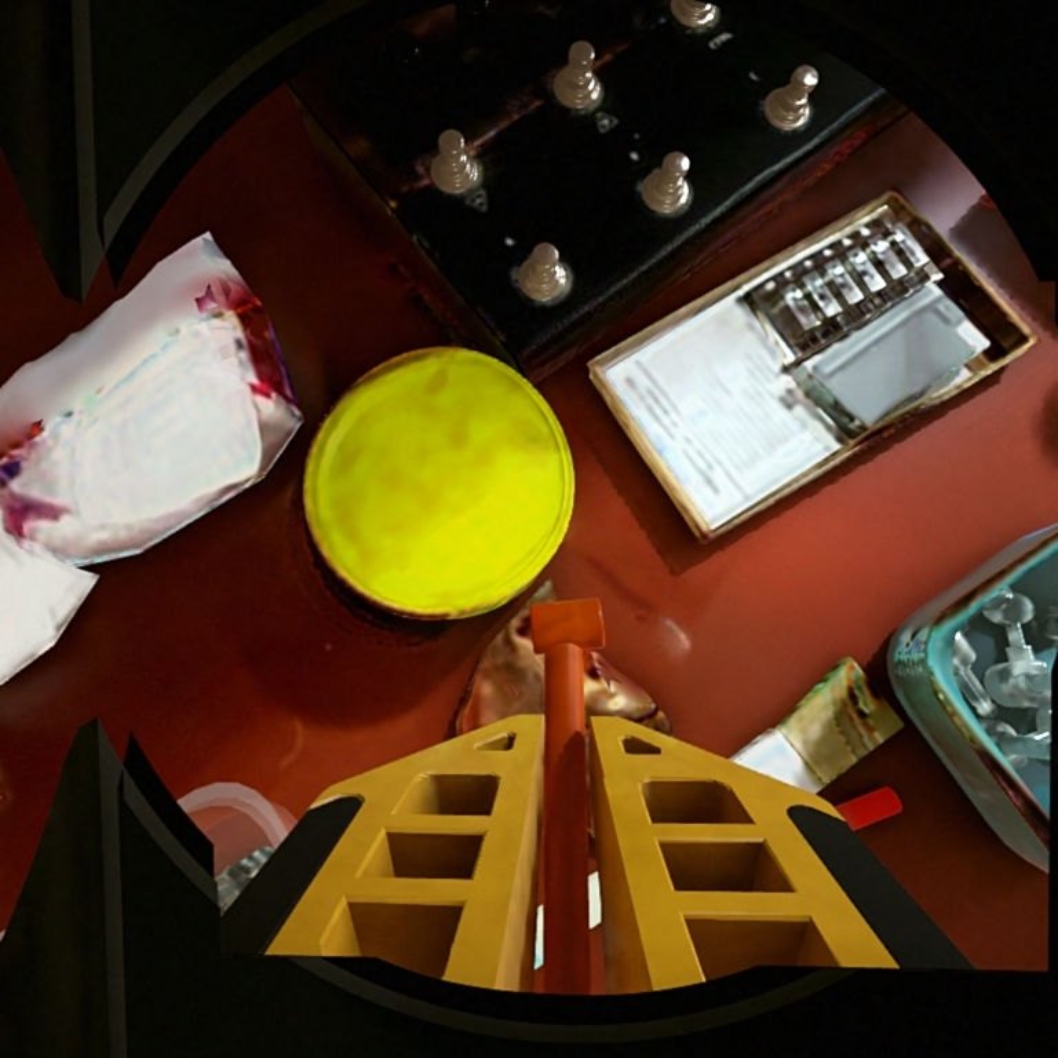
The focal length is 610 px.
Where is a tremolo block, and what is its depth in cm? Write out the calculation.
Position in the image: (897, 336)
Endpoints: (819, 407), (959, 310)
Apparent span = sqrt((959 - 819)^2 + (407 - 310)^2) = 170 px
True span ≈ 6.9 cm
Depth = focal length * true span / apparent span = 610 * 6.9 / 170 = 24.8 cm
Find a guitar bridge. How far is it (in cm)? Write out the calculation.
Position in the image: (803, 295)
Endpoints: (761, 328), (917, 240)
Apparent span = sqrt((917 - 761)^2 + (328 - 240)^2) = 179 px
True span ≈ 7.3 cm
Depth = focal length * true span / apparent span = 610 * 7.3 / 179 = 24.9 cm
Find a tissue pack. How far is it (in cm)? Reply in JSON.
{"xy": [106, 422], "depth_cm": 21.9}
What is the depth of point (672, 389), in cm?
24.6
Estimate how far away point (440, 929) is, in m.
0.057
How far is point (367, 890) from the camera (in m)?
0.056
